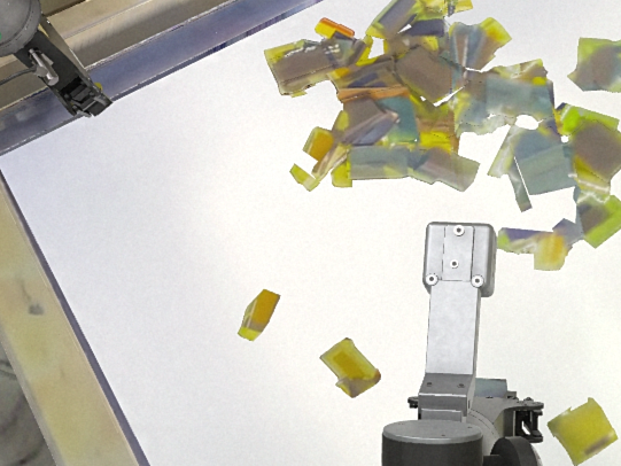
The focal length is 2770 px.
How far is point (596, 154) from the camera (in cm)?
197.8
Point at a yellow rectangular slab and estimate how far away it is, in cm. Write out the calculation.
Position in the image: (354, 364)
Edges: (330, 347), (367, 389)
Span in pixels = sqrt((367 - 330)^2 + (389 - 347)^2) = 56 px
True span: about 4.1 cm
Depth = focal length * true span / span in pixels = 2770 * 4.1 / 56 = 202.8 cm
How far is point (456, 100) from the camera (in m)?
2.016
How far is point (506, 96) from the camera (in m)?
2.010
